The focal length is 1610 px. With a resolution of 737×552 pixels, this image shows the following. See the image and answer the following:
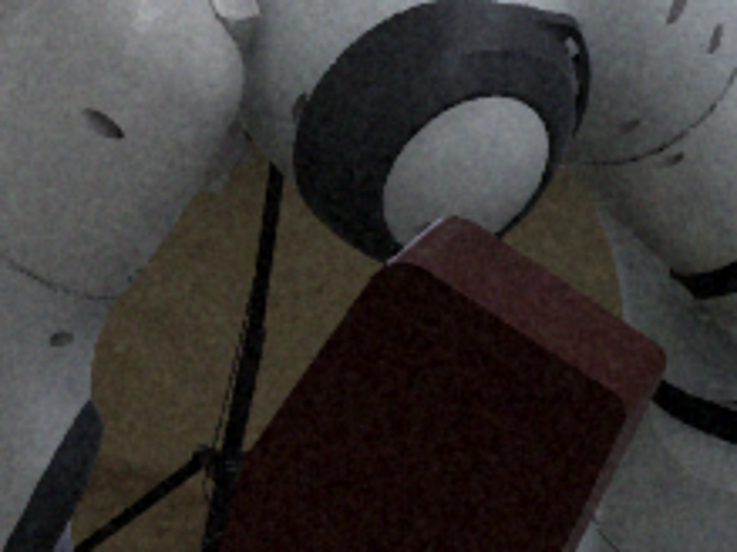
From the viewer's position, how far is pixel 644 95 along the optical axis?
67.4 cm

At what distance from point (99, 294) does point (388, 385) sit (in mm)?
253

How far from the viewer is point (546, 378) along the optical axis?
0.376m

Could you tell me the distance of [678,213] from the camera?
2.434 ft

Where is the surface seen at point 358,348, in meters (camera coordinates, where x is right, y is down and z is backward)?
(-0.002, 0.017, -0.376)

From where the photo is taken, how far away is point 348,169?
0.568 metres

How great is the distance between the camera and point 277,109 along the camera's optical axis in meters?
0.599

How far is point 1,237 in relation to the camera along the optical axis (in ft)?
1.890

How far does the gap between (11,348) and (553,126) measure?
0.216 m

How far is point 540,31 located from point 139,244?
6.61 inches

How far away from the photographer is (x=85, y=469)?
64.2cm

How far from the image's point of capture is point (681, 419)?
2.880 feet

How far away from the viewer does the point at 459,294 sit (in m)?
0.368

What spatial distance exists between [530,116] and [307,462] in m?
0.227

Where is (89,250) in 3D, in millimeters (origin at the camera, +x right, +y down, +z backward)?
(-102, -9, -589)

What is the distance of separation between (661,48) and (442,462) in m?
0.324

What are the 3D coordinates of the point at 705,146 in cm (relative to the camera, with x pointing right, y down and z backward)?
(14.7, -5.7, -70.7)
